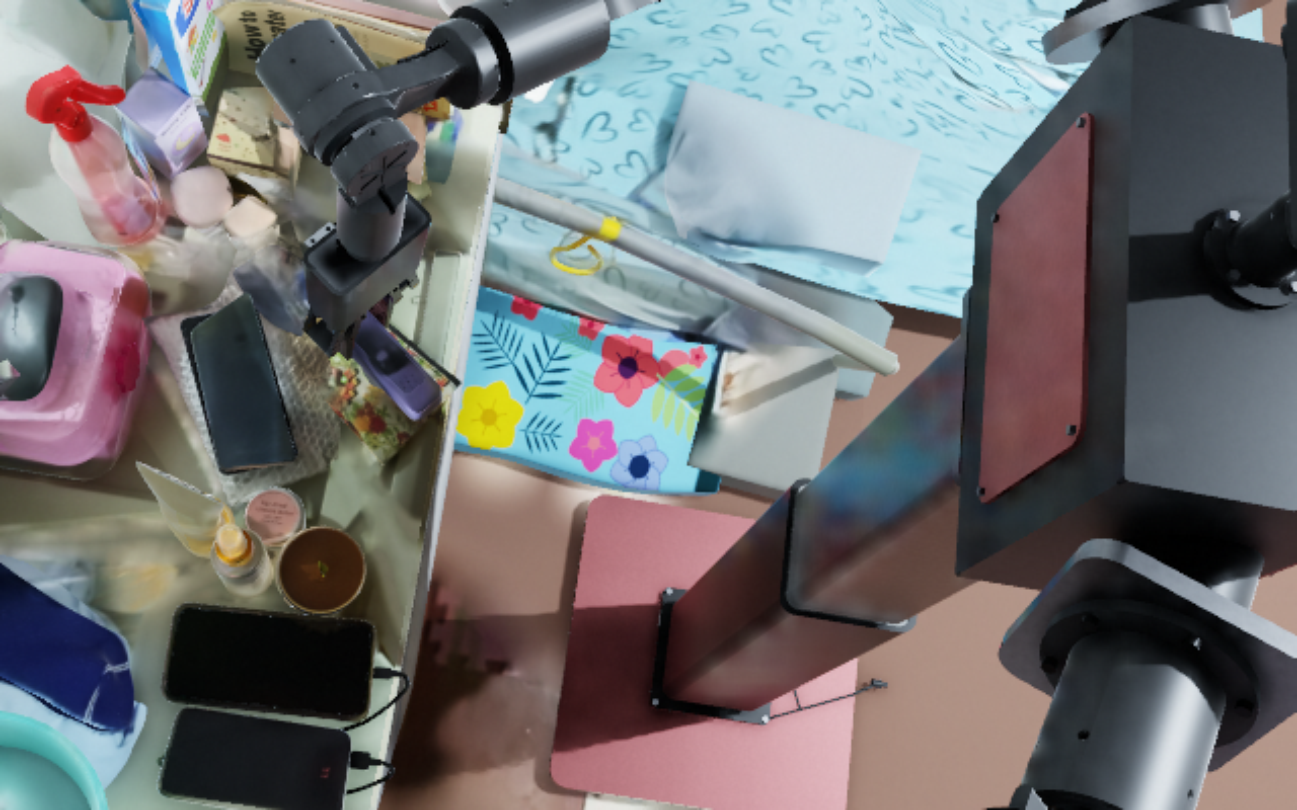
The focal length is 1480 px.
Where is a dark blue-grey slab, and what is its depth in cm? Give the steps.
Position in the image: (252, 401)
Edges: (215, 311), (259, 467)
Apparent size = sqrt((259 - 215)^2 + (467 - 311)^2) = 162 px
Actual size: about 14.6 cm
Depth = focal length * actual size / apparent size = 1480 * 14.6 / 162 = 133.4 cm
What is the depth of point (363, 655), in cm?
124.1
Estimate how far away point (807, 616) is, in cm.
162.9
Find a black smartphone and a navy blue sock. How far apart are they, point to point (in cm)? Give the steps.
Black smartphone: pixel (339, 665), depth: about 123.5 cm
Navy blue sock: pixel (31, 655), depth: about 117.1 cm
Gap across the image: about 23.2 cm
Depth gap = 123.5 - 117.1 = 6.4 cm
Total distance = sqrt(gap across the image^2 + depth gap^2) = sqrt(23.2^2 + 6.4^2) = 24.1 cm
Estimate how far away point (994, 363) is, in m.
1.07
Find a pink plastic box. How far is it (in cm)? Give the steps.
Position in the image: (78, 399)
Edges: (77, 243), (77, 479)
Apparent size = 479 - 243 = 236 px
Actual size: about 20.0 cm
Depth = focal length * actual size / apparent size = 1480 * 20.0 / 236 = 125.4 cm
